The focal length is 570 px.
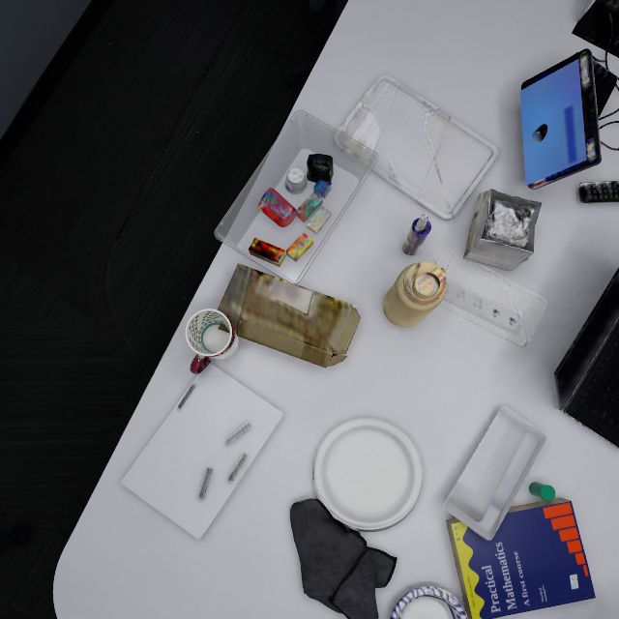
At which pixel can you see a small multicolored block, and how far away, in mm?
(270,252), 1205 mm

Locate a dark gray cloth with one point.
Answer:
(341, 551)

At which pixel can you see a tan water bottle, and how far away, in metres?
(421, 294), 0.968 metres

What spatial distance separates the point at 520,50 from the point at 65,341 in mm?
1659

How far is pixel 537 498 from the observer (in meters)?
1.153

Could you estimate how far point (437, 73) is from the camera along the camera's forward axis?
1329 mm

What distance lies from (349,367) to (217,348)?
0.914ft

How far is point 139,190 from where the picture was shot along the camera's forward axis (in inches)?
82.64

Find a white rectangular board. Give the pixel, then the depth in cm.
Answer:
(201, 430), 116.9 cm

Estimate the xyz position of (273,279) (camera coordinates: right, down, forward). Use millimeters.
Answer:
(-75, -63, 1183)

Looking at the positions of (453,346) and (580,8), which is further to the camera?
(580,8)

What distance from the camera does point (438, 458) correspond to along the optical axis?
116.8cm

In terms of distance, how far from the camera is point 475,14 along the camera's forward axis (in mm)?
1357

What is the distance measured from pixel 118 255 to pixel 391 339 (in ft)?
4.025

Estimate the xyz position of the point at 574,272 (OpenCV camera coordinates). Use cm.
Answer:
(57.6, -8.1, 124.0)

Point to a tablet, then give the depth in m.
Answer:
(574, 89), 1.137 m

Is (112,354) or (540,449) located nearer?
(540,449)

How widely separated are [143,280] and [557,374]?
4.825ft

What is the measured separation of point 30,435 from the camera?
192.8 centimetres

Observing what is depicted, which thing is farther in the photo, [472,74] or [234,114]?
[234,114]

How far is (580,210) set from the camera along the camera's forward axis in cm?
126.6

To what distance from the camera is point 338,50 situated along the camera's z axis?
134.0 centimetres
